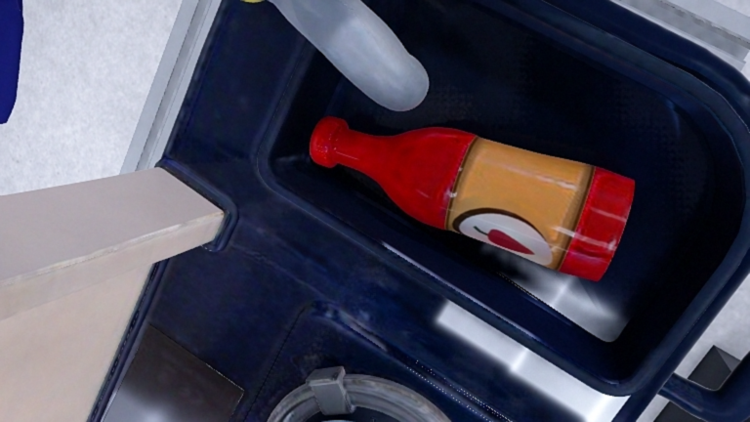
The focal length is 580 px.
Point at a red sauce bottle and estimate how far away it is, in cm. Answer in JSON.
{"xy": [565, 212], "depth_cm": 16.1}
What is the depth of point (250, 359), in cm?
21.2
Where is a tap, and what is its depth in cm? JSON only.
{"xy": [360, 53], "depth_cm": 14.1}
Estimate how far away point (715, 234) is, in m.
0.170
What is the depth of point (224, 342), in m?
0.214
